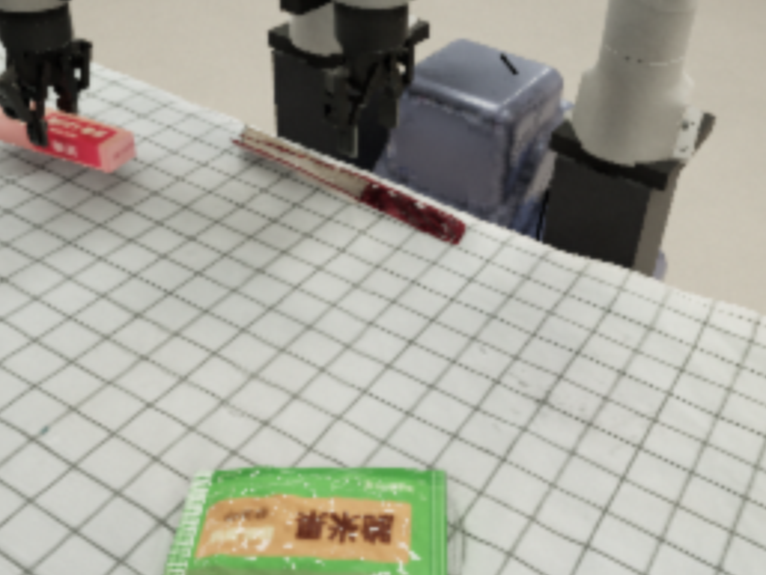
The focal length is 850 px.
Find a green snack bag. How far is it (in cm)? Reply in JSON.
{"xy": [380, 525], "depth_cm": 62.8}
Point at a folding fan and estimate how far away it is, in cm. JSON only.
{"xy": [371, 195], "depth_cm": 100.2}
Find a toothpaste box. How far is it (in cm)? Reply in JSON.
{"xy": [87, 150], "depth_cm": 96.9}
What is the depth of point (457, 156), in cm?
124.1
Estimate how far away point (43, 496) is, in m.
0.651
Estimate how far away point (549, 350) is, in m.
0.839
